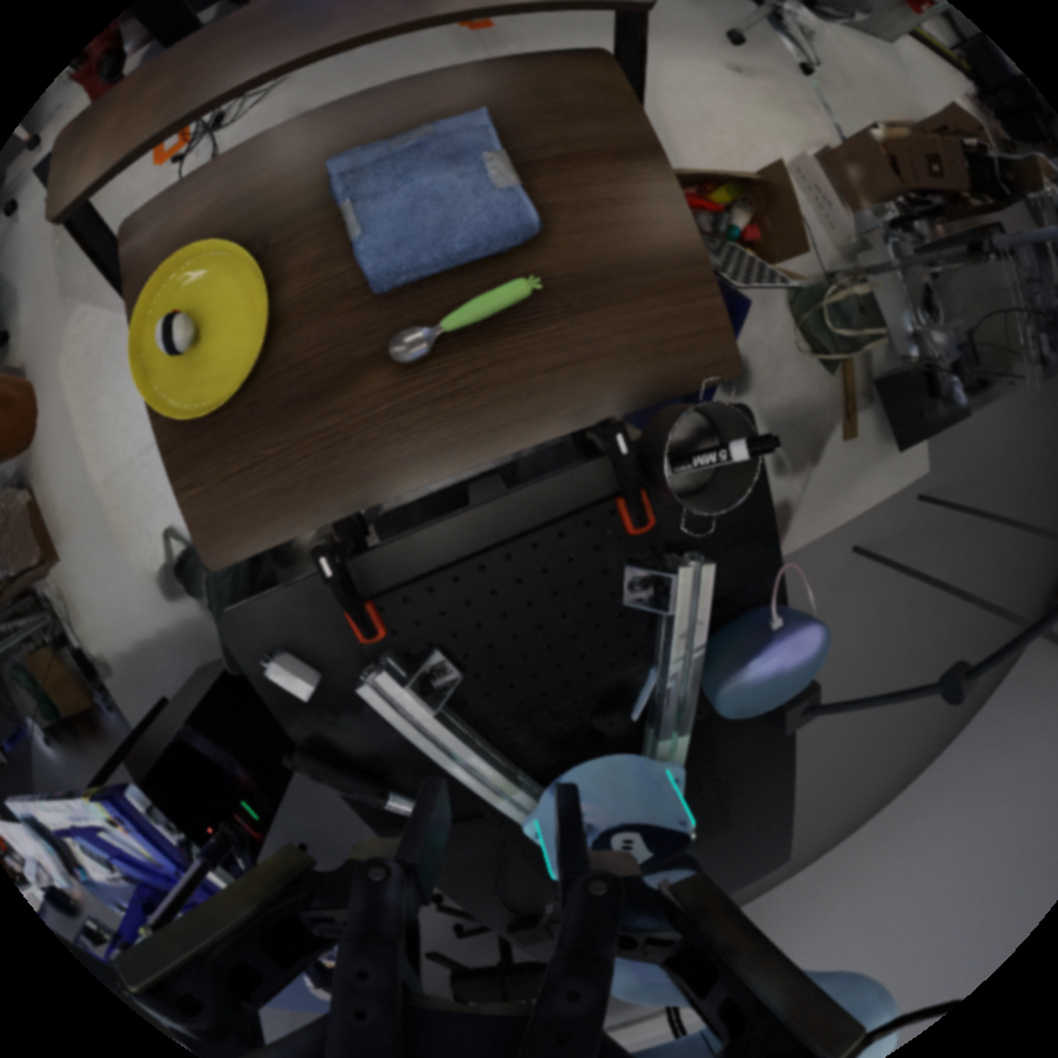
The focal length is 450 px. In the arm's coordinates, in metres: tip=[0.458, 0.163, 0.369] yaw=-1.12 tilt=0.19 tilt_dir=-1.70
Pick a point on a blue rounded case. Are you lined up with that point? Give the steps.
Blue rounded case: at (785, 651)
Going straight down, the gripper lands at: (477, 543)
Error right in the image ≈ 0.276 m
Error up in the image ≈ -0.097 m
Image right, in the arm's axes = (cos(yaw), sin(yaw)) = (cos(-1.12), sin(-1.12)) = (0.436, -0.900)
Image up, in the arm's axes = (-sin(yaw), cos(yaw)) = (0.900, 0.436)
Move = error right * image right + error up * image up = 0.276 * (0.436, -0.900) + (-0.097) * (0.900, 0.436) = (0.033, -0.291) m
Target = tip + move = (0.458, 0.163) + (0.033, -0.291) = (0.491, -0.128) m
Length of the move = sqrt(0.033^2 + (-0.291)^2) = 0.293 m
Lined up (within 0.02 m)? 0.293 >= 0.02, so no
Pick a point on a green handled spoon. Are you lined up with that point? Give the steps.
Green handled spoon: at (499, 298)
Going straight down, the gripper lands at: (477, 543)
Error right in the image ≈ 0.024 m
Error up in the image ≈ 0.219 m
Image right, in the arm's axes = (cos(yaw), sin(yaw)) = (cos(-1.12), sin(-1.12)) = (0.436, -0.900)
Image up, in the arm's axes = (-sin(yaw), cos(yaw)) = (0.900, 0.436)
Move = error right * image right + error up * image up = 0.024 * (0.436, -0.900) + 0.219 * (0.900, 0.436) = (0.208, 0.074) m
Target = tip + move = (0.458, 0.163) + (0.208, 0.074) = (0.666, 0.237) m
Length of the move = sqrt(0.208^2 + 0.074^2) = 0.221 m
Lined up (within 0.02 m)? 0.221 >= 0.02, so no
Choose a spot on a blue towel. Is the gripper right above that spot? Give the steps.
Blue towel: at (414, 203)
Going straight down, the gripper lands at: (477, 543)
Error right in the image ≈ -0.056 m
Error up in the image ≈ 0.315 m
Image right, in the arm's axes = (cos(yaw), sin(yaw)) = (cos(-1.12), sin(-1.12)) = (0.436, -0.900)
Image up, in the arm's axes = (-sin(yaw), cos(yaw)) = (0.900, 0.436)
Move = error right * image right + error up * image up = -0.056 * (0.436, -0.900) + 0.315 * (0.900, 0.436) = (0.259, 0.188) m
Target = tip + move = (0.458, 0.163) + (0.259, 0.188) = (0.717, 0.351) m
Length of the move = sqrt(0.259^2 + 0.188^2) = 0.320 m
Lined up (within 0.02 m)? 0.320 >= 0.02, so no
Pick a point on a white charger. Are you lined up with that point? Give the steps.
White charger: at (291, 677)
Going straight down, the gripper lands at: (477, 543)
Error right in the image ≈ -0.193 m
Error up in the image ≈ -0.122 m
Image right, in the arm's axes = (cos(yaw), sin(yaw)) = (cos(-1.12), sin(-1.12)) = (0.436, -0.900)
Image up, in the arm's axes = (-sin(yaw), cos(yaw)) = (0.900, 0.436)
Move = error right * image right + error up * image up = -0.193 * (0.436, -0.900) + (-0.122) * (0.900, 0.436) = (-0.194, 0.121) m
Target = tip + move = (0.458, 0.163) + (-0.194, 0.121) = (0.264, 0.284) m
Length of the move = sqrt((-0.194)^2 + 0.121^2) = 0.229 m
Lined up (within 0.02 m)? 0.229 >= 0.02, so no
